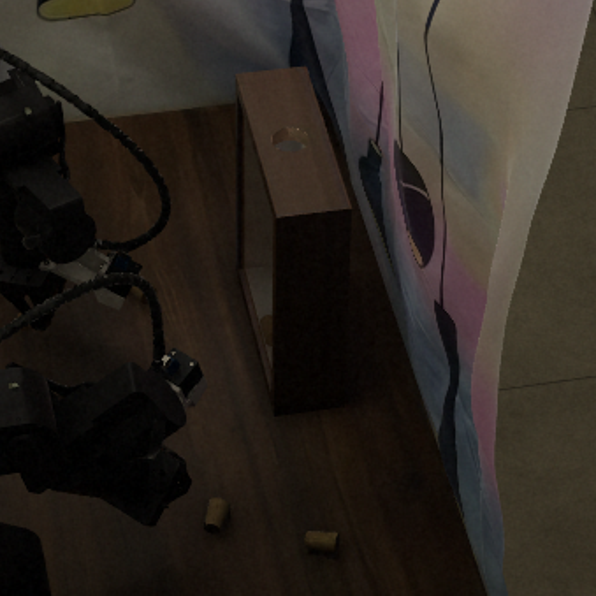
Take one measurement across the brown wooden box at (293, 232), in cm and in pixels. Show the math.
Physical size ~ 35.2 cm
Opposite edges: (293, 67), (293, 414)
Apparent size = 414 - 67 = 347 px
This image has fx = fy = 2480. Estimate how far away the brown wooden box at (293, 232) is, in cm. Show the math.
Distance = focal length * physical size / apparent size = 2480 * 35.2 / 347 = 251.6 cm
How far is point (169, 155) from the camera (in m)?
2.81
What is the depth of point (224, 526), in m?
2.40
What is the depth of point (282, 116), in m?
2.45
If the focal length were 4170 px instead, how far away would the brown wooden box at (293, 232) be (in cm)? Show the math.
Distance = focal length * physical size / apparent size = 4170 * 35.2 / 347 = 423.0 cm
